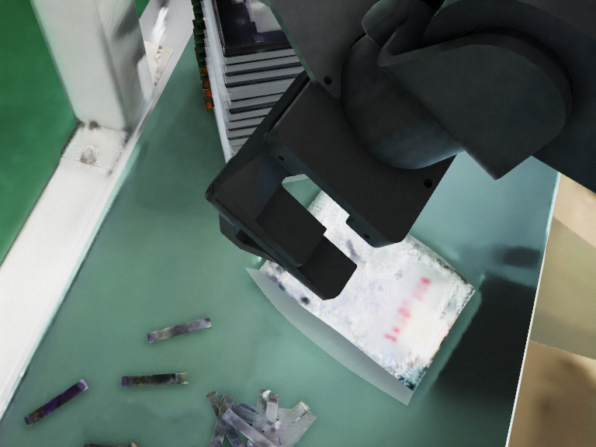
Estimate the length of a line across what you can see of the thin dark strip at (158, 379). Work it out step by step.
Physical size: about 4.3 cm
Opposite edges: (121, 381), (187, 378)
Size in the image = sqrt((187 - 121)^2 + (381 - 378)^2) = 66 px
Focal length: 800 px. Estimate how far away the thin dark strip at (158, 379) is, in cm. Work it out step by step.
Distance from the camera = focal length * physical size / size in the image = 800 * 4.3 / 66 = 52.1 cm
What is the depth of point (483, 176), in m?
0.620
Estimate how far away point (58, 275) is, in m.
0.569
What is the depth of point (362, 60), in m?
0.291
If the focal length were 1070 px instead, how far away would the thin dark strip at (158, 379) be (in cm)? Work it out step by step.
Distance from the camera = focal length * physical size / size in the image = 1070 * 4.3 / 66 = 69.7 cm
